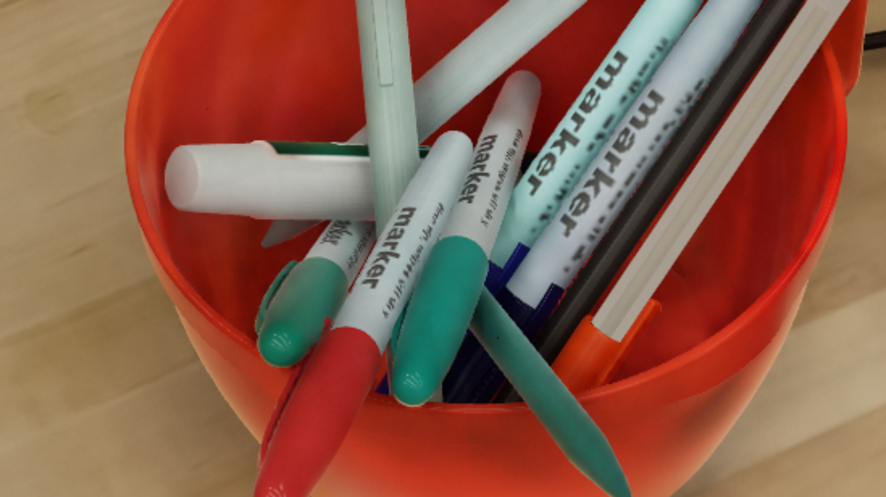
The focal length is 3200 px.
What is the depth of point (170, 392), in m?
0.685
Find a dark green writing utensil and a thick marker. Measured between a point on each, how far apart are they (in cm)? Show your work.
Dark green writing utensil: at (546, 402), depth ≈ 55.7 cm
Thick marker: at (280, 167), depth ≈ 63.5 cm
Difference across the image ≈ 6.8 cm
Depth difference = 63.5 - 55.7 = 7.8 cm
Distance = √(difference across the image² + depth difference²) = √(6.8² + 7.8²) = 10.3 cm
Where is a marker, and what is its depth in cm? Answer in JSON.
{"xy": [570, 226], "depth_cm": 64.0}
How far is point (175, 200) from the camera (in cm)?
63.1
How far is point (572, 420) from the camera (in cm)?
54.5
